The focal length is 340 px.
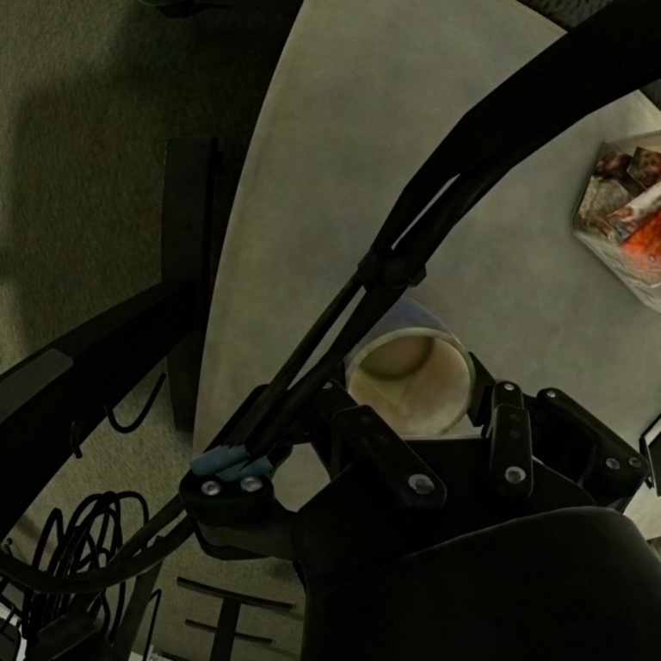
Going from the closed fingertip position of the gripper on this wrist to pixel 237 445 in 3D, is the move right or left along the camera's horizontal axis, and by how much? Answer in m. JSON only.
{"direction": "left", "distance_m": 0.058}

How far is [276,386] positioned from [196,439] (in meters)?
0.238

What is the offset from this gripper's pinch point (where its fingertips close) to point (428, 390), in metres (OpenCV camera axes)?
(0.018, 0.017, 0.008)

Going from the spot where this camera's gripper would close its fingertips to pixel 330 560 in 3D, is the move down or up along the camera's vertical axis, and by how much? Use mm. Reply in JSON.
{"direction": "down", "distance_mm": 30}

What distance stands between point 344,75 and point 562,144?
0.162 meters

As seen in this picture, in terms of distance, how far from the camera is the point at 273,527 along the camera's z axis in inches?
2.80

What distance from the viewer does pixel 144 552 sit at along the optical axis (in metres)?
0.068

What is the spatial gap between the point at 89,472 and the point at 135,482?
215mm

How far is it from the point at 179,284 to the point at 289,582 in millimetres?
1219

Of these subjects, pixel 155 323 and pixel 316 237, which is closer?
pixel 316 237

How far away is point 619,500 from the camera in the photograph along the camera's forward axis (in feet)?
0.224

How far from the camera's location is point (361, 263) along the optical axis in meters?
0.057

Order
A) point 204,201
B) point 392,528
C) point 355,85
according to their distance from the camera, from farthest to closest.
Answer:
point 204,201 → point 355,85 → point 392,528

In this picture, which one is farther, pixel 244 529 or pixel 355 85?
pixel 355 85

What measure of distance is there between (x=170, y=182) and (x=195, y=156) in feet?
0.210

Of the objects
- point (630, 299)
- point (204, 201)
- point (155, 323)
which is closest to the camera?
point (630, 299)

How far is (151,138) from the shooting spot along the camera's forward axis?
22.15 inches

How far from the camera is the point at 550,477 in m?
0.075

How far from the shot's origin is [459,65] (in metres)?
0.165

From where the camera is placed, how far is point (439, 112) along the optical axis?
7.04 inches

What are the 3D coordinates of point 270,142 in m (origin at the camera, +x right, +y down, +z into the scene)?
(-0.038, -0.119, 0.188)

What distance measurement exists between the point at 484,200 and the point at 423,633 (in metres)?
0.230

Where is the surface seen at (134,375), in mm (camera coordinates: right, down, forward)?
(-254, 59, 385)

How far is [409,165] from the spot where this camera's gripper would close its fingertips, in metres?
0.123

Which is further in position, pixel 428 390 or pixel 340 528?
pixel 428 390

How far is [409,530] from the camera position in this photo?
64mm

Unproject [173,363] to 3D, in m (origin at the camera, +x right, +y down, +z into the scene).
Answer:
(-0.317, 0.067, 0.630)
